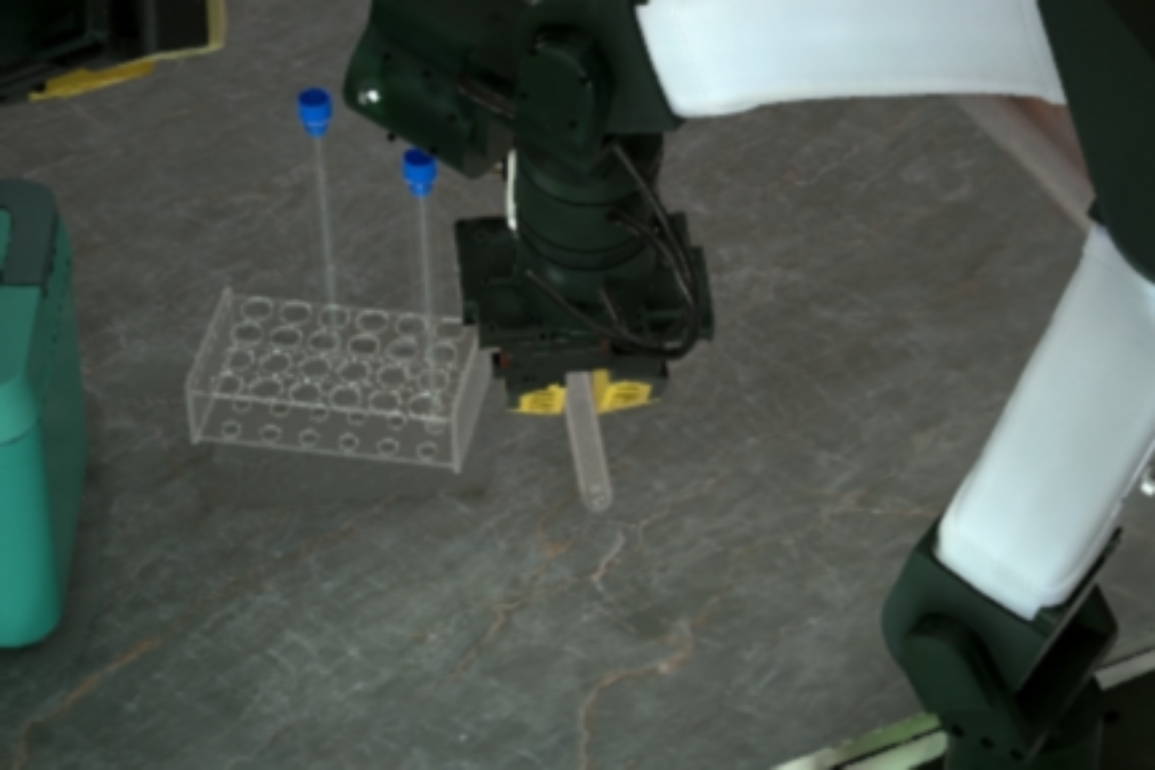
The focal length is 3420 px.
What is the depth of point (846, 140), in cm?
181.0
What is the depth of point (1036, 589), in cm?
129.9
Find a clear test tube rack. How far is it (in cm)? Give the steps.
Location: (303, 364)
Edge pixels: (195, 362), (480, 403)
Apparent size = √((480 - 195)² + (403 - 362)²) = 288 px
Physical size ≈ 13.6 cm
Depth = focal length · physical size / apparent size = 3420 · 13.6 / 288 = 161.5 cm
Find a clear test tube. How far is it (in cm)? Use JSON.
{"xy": [584, 461], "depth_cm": 144.1}
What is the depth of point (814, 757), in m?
1.47
